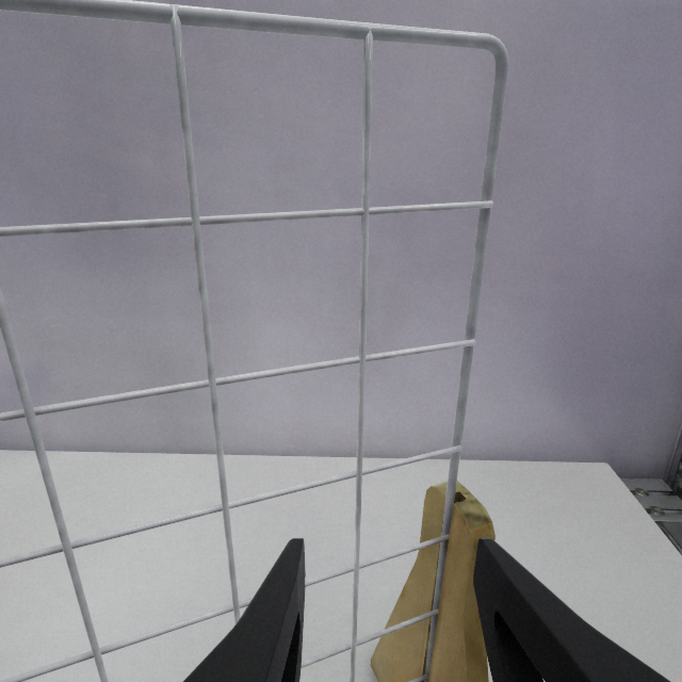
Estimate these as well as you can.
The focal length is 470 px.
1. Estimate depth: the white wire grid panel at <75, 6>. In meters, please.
~0.103 meters.
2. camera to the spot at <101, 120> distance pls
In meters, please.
~0.439 meters.
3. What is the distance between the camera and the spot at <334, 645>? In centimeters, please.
~35.0 centimeters.
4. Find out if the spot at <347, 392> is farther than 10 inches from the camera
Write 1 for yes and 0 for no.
1
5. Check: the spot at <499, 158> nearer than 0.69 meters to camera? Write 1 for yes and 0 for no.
1
